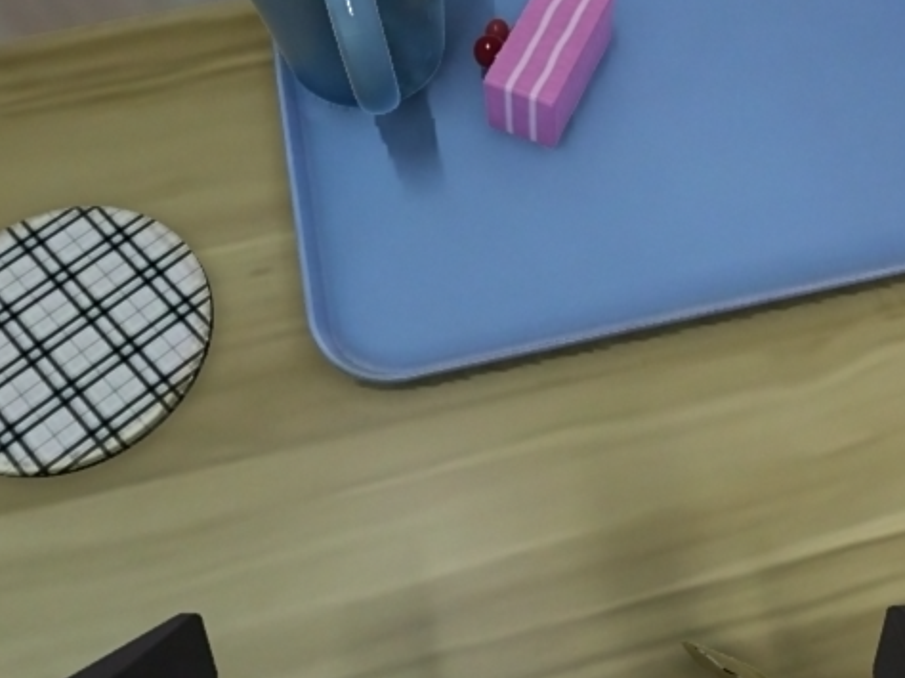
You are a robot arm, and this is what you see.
left-right and up-down from the gripper axis to the pink pastry	Left 0.2 inches, up 2.7 inches.
jaw tips to the surface at (71, 405) forward along the approach axis	5.9 inches.
the blue tray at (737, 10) left or right of hand	Right.
the plaid round coaster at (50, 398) left-right offset from the gripper axis	Left 6.9 inches.
the surface at (749, 302) lateral side vs the fingertips	Right.
Hand cam up/down from the gripper's centerline for the blue tray	Up.
